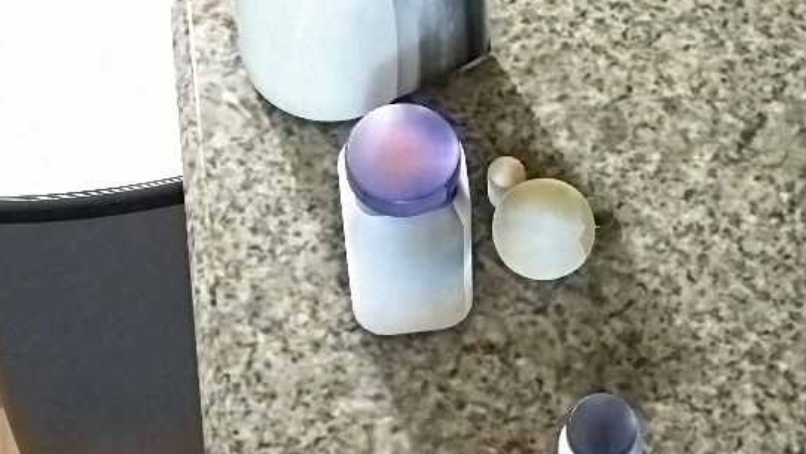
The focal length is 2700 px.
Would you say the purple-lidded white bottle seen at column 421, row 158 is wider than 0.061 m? yes
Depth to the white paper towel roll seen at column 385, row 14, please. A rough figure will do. Depth: 1.8 m.
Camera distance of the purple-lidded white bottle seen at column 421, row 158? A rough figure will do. It's 1.7 m away.
